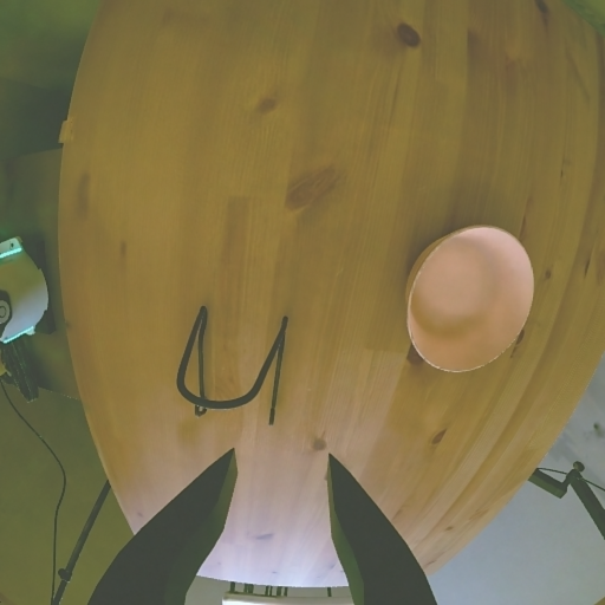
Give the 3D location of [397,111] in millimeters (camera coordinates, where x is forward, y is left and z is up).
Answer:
(214, -80, 160)

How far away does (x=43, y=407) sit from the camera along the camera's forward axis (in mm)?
775

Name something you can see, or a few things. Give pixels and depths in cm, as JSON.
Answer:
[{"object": "black wire stand", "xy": [192, 397], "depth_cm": 14.5}, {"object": "pink bowl", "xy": [473, 299], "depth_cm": 27.1}]

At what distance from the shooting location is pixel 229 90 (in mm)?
205

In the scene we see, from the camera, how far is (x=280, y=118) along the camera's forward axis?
0.709 feet

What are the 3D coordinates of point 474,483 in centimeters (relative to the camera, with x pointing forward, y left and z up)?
(38.6, -28.1, -29.7)

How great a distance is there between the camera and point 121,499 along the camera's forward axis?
0.383m

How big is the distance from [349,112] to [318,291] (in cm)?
15.6

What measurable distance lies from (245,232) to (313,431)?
22.5cm

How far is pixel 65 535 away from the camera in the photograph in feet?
1.960

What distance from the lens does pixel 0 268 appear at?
0.316 m

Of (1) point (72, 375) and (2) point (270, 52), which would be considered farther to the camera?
(1) point (72, 375)

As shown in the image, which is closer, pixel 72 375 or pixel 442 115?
pixel 442 115

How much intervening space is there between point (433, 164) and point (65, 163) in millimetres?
344

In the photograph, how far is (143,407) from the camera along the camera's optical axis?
30.9 centimetres

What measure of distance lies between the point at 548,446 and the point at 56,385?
0.970 metres

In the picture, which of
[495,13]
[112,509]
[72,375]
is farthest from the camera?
[112,509]

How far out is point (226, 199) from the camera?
9.35 inches
